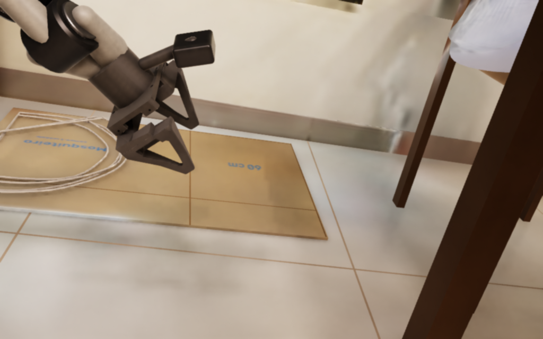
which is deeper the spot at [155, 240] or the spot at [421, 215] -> Given the spot at [155, 240] and the spot at [421, 215], the farther one from the lens is the spot at [421, 215].
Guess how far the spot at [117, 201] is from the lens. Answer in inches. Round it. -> As far as I can tell, the spot at [117, 201] is 45 inches from the camera.
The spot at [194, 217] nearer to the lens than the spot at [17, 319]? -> No
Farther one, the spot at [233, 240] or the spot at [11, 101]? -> When the spot at [233, 240] and the spot at [11, 101] are compared by camera distance, the farther is the spot at [11, 101].
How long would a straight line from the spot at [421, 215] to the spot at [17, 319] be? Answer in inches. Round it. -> The actual distance between the spot at [421, 215] and the spot at [17, 319] is close to 39 inches.
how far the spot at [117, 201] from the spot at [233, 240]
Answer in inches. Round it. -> In the real scene, the spot at [117, 201] and the spot at [233, 240] are separated by 11 inches, point to point.
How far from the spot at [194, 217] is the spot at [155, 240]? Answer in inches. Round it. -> The spot at [155, 240] and the spot at [194, 217] are 5 inches apart.
